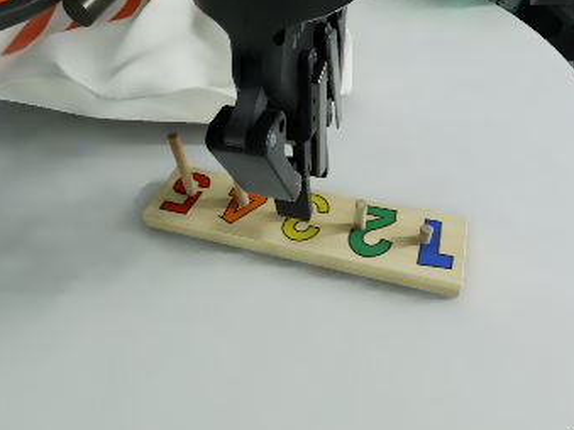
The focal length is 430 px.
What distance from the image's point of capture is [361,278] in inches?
10.44

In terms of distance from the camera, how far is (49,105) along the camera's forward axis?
385 millimetres

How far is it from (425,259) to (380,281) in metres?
0.03

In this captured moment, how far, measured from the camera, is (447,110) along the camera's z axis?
373mm

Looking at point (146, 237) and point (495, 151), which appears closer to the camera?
point (146, 237)

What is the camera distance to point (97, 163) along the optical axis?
1.184 ft

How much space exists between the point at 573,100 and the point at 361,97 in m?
0.18

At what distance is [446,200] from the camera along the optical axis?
0.30 metres

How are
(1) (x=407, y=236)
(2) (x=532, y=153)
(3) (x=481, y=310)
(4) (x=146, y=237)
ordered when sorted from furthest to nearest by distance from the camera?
(2) (x=532, y=153) → (4) (x=146, y=237) → (1) (x=407, y=236) → (3) (x=481, y=310)

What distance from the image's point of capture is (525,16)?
582mm

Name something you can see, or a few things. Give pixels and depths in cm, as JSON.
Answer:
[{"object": "wooden number board", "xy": [422, 236], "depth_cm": 25.7}]

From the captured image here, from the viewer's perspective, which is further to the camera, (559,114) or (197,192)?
(559,114)

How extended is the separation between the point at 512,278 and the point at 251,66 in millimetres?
200

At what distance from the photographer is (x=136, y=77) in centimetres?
33.9

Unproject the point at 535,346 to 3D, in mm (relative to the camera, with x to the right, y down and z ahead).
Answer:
(134, 71, 228)

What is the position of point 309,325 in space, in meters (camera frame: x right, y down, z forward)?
(0.013, 0.064, 0.247)

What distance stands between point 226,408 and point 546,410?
15.8 centimetres

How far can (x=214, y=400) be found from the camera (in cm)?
22.3
